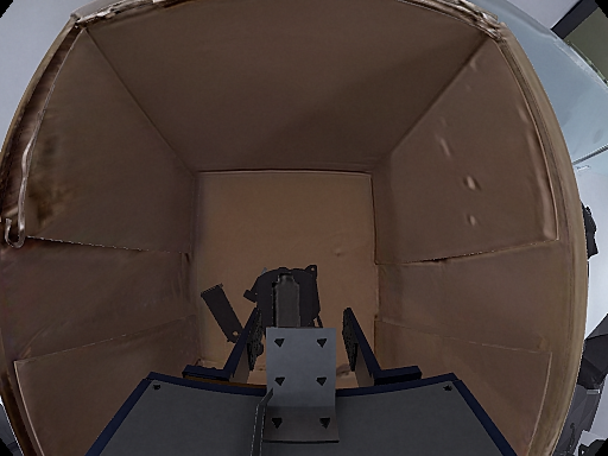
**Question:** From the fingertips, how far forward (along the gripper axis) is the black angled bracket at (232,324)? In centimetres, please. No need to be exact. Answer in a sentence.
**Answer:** Depth-wise, along the approach, the black angled bracket at (232,324) lies in front of the fingers by 12 centimetres.

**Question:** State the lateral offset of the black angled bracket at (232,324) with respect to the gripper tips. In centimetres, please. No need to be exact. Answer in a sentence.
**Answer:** Seen from the wrist camera, the black angled bracket at (232,324) is offset from the fingertips by 10 centimetres left.

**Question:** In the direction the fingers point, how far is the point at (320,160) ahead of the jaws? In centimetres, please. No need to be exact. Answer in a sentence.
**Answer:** Moving straight along its axis, the tool tip reaches the level of the point at (320,160) after 15 centimetres.

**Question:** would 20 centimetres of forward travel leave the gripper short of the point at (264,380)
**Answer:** No

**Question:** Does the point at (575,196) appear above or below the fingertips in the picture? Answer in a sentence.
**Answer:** In the picture, the point at (575,196) is above the fingertips.

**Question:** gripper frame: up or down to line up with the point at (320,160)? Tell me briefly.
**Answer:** Move up.

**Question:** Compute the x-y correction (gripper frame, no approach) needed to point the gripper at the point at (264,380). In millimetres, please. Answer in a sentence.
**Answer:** It's 57 millimetres left and 164 millimetres down in the gripper's frame.

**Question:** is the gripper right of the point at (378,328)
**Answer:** No

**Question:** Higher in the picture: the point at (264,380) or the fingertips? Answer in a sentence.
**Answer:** The fingertips are higher in the picture.

